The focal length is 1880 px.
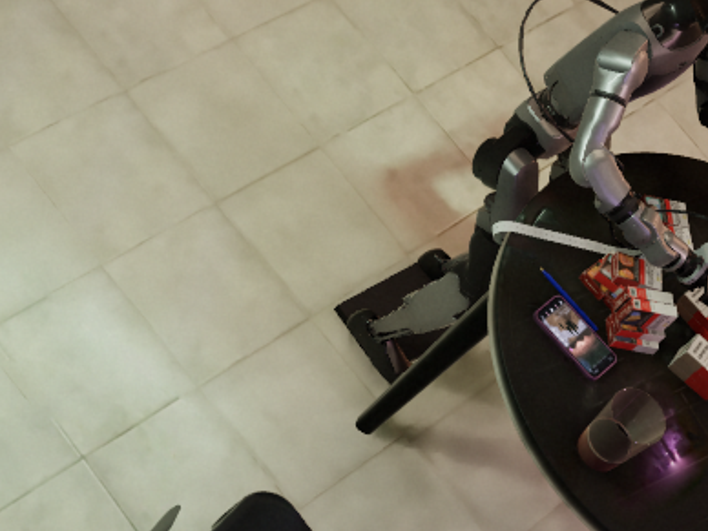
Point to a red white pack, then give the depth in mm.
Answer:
(643, 312), 3293 mm

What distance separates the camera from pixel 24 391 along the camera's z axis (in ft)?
12.051

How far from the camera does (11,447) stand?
11.823 ft

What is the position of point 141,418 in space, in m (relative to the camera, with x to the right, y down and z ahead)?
(-0.423, 0.305, 3.753)

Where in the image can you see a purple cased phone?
[550, 322]

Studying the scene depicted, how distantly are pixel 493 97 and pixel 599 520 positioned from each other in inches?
65.95

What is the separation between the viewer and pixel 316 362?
157.37 inches

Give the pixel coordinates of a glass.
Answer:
[617,426]

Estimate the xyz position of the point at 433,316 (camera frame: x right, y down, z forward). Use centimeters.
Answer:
(16.2, 10.4, 383.2)

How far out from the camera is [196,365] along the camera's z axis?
12.685ft

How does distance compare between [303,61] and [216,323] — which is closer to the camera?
[216,323]

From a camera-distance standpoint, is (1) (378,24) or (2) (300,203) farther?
(1) (378,24)

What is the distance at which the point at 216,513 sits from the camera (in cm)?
372.1

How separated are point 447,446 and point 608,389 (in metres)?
0.797

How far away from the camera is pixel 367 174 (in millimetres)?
4308

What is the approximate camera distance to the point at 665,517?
3.205 m

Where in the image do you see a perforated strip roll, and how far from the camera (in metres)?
[551,238], 3.421 metres

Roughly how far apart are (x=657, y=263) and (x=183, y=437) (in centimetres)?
106.7

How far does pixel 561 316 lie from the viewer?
10.900 ft

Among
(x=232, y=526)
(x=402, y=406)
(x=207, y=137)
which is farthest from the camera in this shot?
(x=207, y=137)

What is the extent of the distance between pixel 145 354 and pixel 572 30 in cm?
160.9
